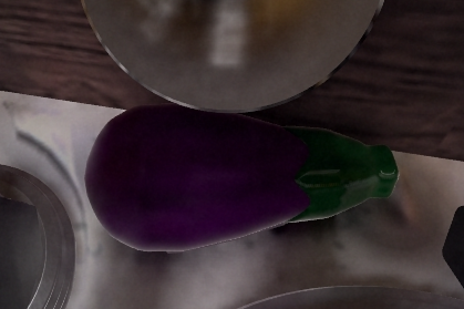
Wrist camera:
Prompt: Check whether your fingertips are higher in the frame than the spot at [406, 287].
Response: Yes.

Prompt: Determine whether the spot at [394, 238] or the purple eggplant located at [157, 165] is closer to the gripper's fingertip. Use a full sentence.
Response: Considering the spot at [394, 238] and the purple eggplant located at [157, 165], the one nearest the gripper tips turns out to be the purple eggplant located at [157, 165].

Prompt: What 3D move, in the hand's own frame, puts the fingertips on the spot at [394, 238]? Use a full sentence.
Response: Measured from the fingertips in gripper coordinates, the spot at [394, 238] lies 39 mm to the right, 19 mm down and 18 mm forward.

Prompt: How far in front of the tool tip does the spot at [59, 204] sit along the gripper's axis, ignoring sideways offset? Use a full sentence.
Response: Along the tool axis, the spot at [59, 204] sits beyond the tool tip by 28 mm.

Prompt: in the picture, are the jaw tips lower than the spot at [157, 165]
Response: Yes.

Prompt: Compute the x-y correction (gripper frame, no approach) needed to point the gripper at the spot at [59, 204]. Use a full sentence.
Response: The sideways and vertical offset from the gripper's axis to the spot at [59, 204] is 40 mm to the left and 17 mm down.

